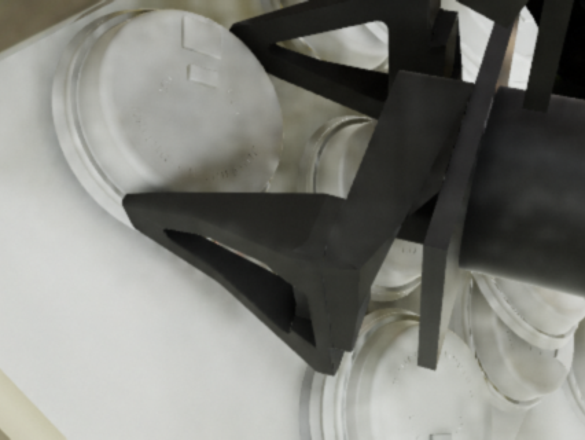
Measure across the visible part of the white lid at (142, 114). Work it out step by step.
Real size ≈ 7.6 cm
Opposite edges: (57, 139), (269, 79)
Size in the image = √((269 - 57)² + (139 - 79)²) = 220 px
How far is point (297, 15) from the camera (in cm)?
24.0
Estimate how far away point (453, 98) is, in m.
0.19
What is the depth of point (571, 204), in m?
0.18
